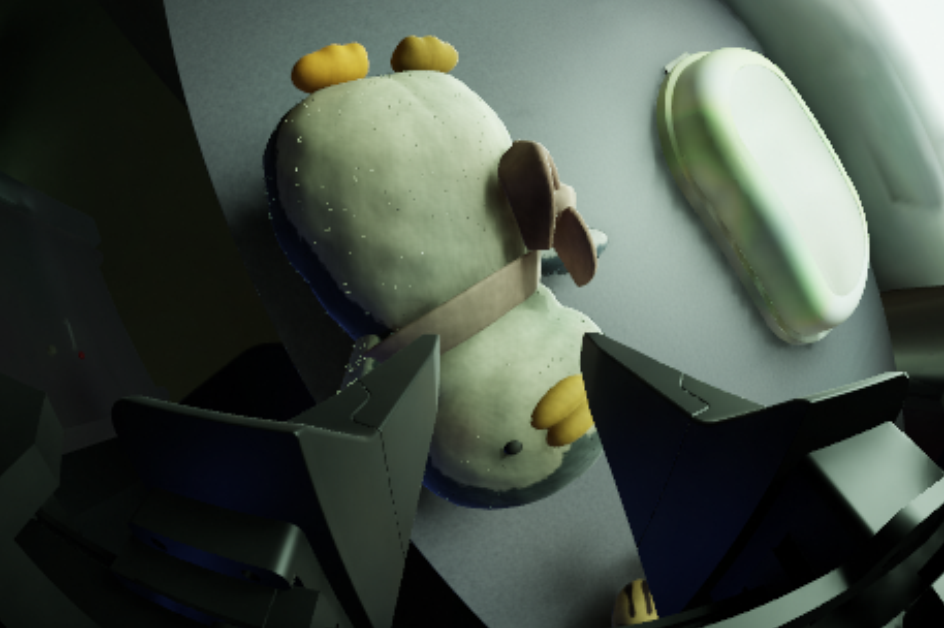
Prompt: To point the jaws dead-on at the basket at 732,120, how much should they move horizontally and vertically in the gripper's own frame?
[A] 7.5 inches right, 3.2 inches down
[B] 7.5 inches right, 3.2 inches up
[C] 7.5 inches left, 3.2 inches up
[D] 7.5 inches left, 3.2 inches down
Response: B

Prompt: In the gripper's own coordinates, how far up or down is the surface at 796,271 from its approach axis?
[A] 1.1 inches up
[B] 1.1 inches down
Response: B

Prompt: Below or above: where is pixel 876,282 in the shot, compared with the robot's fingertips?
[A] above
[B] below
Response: A

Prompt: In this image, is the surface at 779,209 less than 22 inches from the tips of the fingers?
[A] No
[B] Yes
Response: B

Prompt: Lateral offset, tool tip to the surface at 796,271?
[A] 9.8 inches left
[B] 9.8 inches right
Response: B

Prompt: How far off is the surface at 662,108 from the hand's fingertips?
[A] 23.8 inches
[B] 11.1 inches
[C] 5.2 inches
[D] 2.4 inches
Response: B

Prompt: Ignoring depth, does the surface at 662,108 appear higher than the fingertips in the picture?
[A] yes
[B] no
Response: A

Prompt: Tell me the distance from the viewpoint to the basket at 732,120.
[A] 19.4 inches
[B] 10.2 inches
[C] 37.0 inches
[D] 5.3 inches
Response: B

